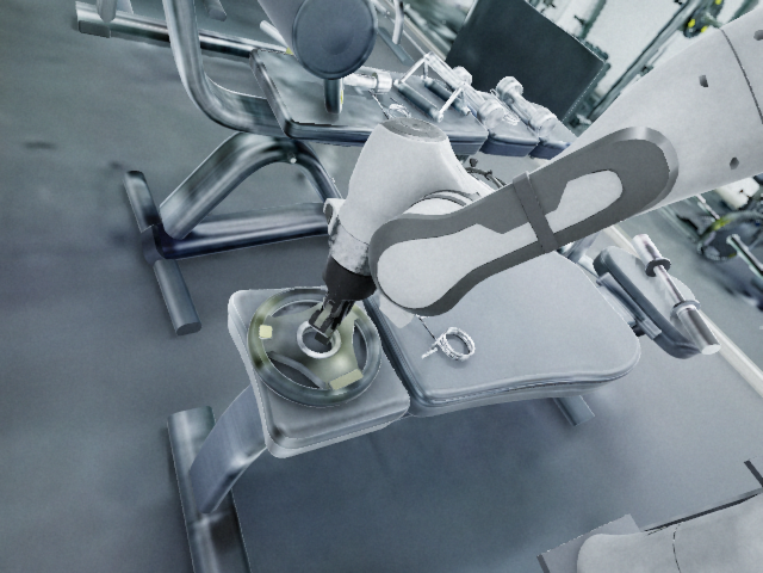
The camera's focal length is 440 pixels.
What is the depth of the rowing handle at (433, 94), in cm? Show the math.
Actual size ≈ 14.3 cm
Edge pixels: (420, 109), (455, 72)
Apparent size = √((455 - 420)² + (109 - 72)²) = 51 px
Distance = focal length × actual size / apparent size = 440 × 14.3 / 51 = 123.4 cm
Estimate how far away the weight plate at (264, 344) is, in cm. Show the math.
Actual size ≈ 20.3 cm
Edge pixels: (252, 317), (374, 378)
Apparent size = √((374 - 252)² + (378 - 317)²) = 136 px
Distance = focal length × actual size / apparent size = 440 × 20.3 / 136 = 65.7 cm
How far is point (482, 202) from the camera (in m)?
0.34
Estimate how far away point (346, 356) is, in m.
0.67
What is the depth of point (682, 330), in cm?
116.8
